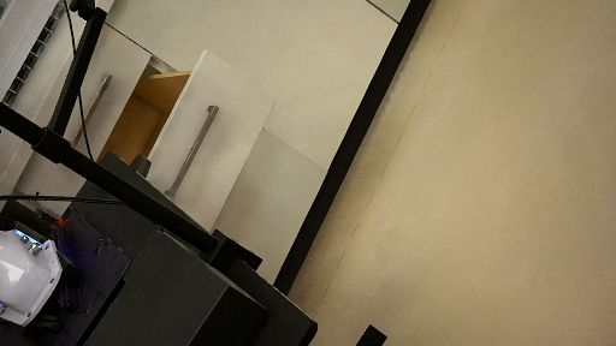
- What is the depth value of the spot at pixel (231, 338)?
- Somewhere near 3.07 meters.
- Is distance camera to the spot at pixel (375, 54) smaller than 2 meters? Yes or no?
- No
- Depth estimate for the spot at pixel (238, 210), please.
- That's 4.69 meters.
- What's the depth of the spot at pixel (422, 3) in this frame?
- About 5.07 meters from the camera.
- Give me the range from the camera to the spot at pixel (409, 212).
- 4.59 meters from the camera.
